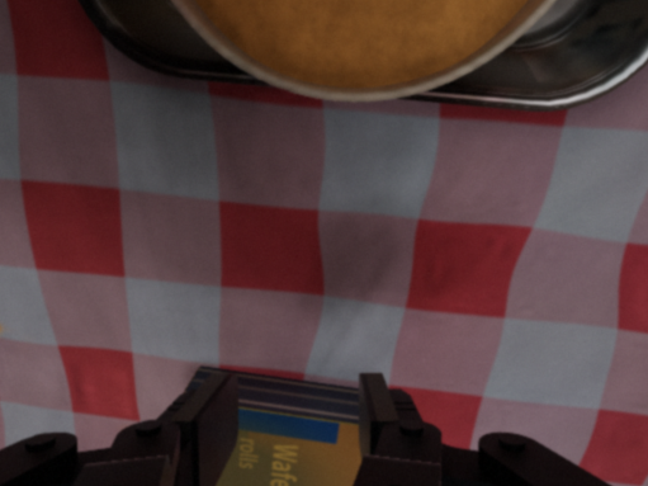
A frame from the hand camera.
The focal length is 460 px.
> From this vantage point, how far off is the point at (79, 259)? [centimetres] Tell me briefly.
21.2 cm or so.
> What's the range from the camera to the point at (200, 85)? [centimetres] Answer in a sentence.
I'd estimate 18.1 cm.
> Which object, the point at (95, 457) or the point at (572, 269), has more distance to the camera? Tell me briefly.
the point at (572, 269)
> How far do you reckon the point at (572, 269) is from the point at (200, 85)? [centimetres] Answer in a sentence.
I'd say 16.8 cm.
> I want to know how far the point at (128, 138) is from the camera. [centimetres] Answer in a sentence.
I'd estimate 19.1 cm.
